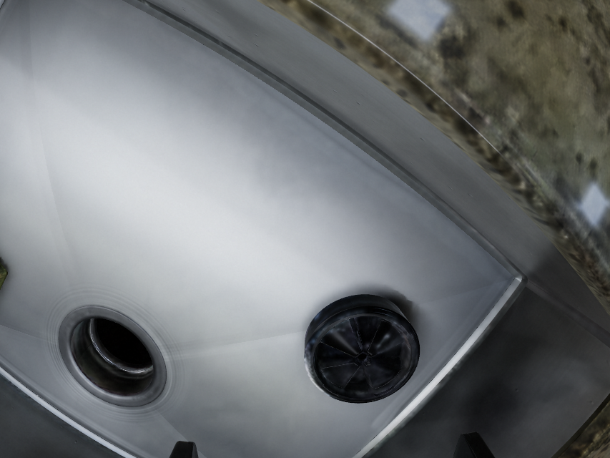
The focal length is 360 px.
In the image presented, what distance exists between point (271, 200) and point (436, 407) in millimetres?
226

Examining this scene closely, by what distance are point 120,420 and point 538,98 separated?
0.403 meters

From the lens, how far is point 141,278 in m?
0.257

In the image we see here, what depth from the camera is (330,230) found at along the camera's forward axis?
253 mm

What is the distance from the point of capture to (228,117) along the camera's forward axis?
228 millimetres

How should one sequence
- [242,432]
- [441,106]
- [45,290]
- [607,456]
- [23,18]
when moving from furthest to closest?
1. [242,432]
2. [45,290]
3. [23,18]
4. [607,456]
5. [441,106]

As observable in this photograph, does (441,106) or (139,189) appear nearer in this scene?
(441,106)

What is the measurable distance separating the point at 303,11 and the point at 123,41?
200 mm

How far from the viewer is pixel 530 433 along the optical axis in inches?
6.99

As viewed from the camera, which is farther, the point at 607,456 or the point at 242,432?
the point at 242,432

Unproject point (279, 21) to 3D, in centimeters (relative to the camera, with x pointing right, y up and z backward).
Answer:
(-0.8, 6.7, -10.2)

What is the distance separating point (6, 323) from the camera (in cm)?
25.9

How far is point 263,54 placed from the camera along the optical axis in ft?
0.551

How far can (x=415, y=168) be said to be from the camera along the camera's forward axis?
0.202 meters

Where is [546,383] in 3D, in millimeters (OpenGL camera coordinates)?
(168, -106, -191)

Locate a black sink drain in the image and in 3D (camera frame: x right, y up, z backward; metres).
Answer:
(359, 328), at (0.041, -0.075, -0.260)

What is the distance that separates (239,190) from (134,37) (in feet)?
0.451

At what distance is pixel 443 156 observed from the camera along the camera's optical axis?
0.131m
